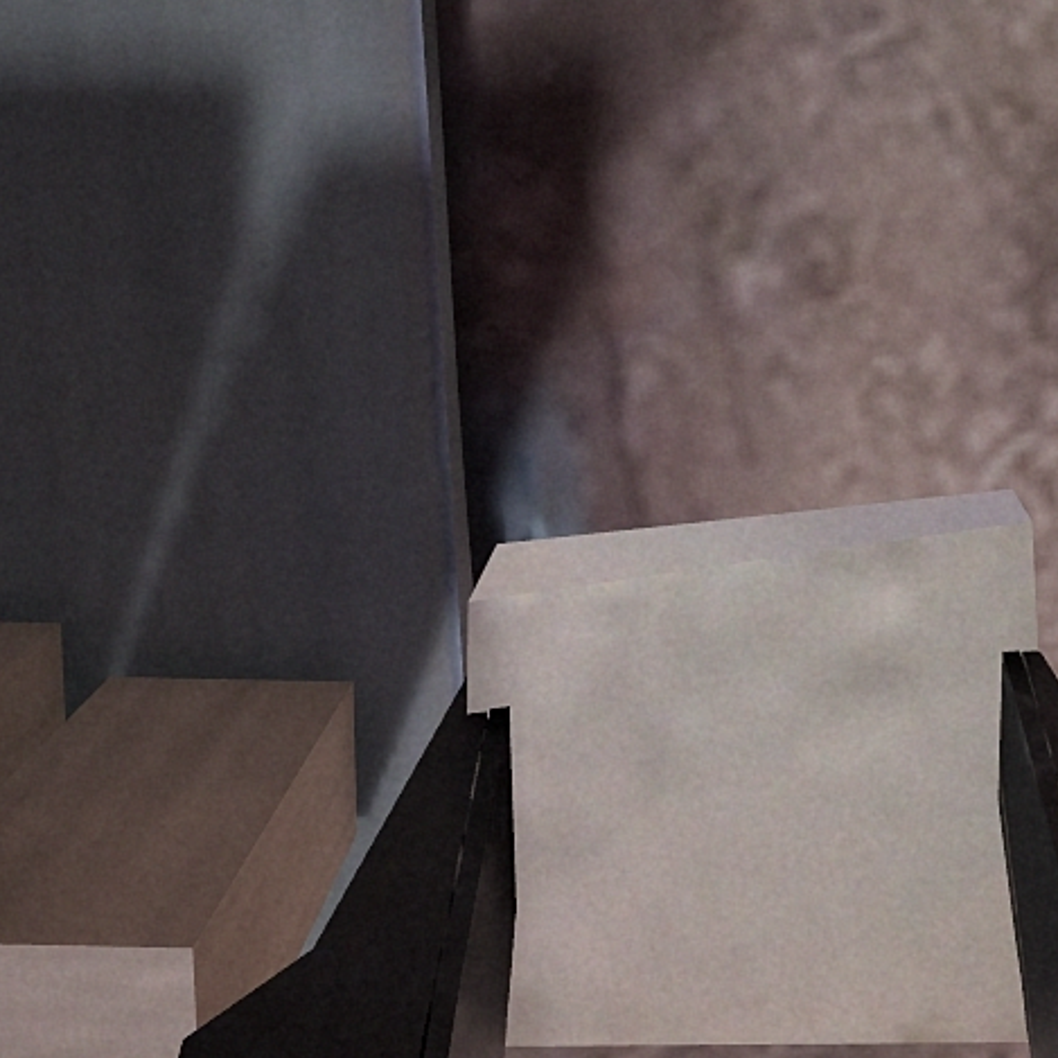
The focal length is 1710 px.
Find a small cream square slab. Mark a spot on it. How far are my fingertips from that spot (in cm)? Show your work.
Where the fingertips would meet: pixel (760, 665), depth ≈ 11.2 cm
Small cream square slab: pixel (684, 824), depth ≈ 10.6 cm
Forward = object depth - fingertip depth = 10.6 - 11.2 = -0.6 cm
Right of the fingertips ≈ -0.5 cm
Down from the fingertips ≈ 0.9 cm
Straight-line distance = √(forward² + right² + down²) = √((-0.6)² + (-0.5)² + 0.9²) = 1.2 cm
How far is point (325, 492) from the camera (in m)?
0.25
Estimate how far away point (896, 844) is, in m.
0.11
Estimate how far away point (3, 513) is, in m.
0.25
